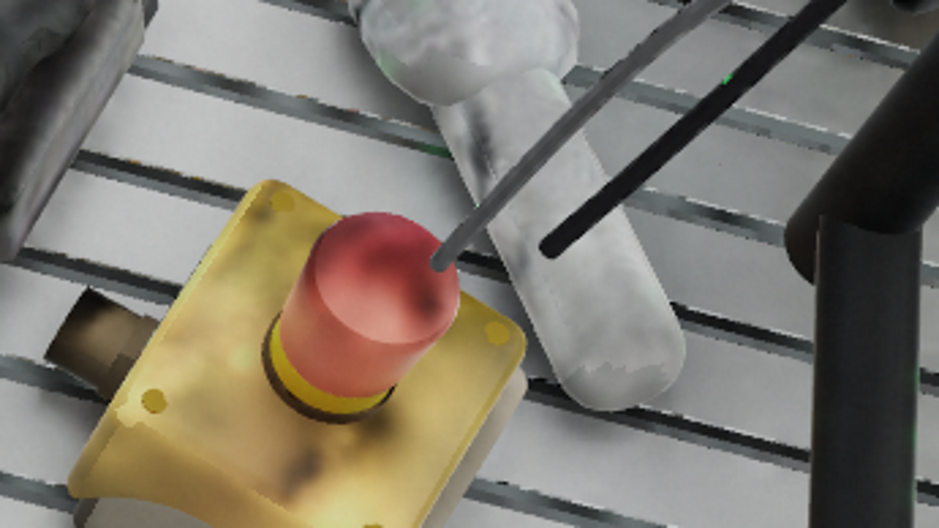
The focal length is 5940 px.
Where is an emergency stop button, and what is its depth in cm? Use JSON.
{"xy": [300, 447], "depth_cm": 132.1}
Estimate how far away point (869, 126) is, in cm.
121.5
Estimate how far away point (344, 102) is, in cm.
144.1
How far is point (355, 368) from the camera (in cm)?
129.9
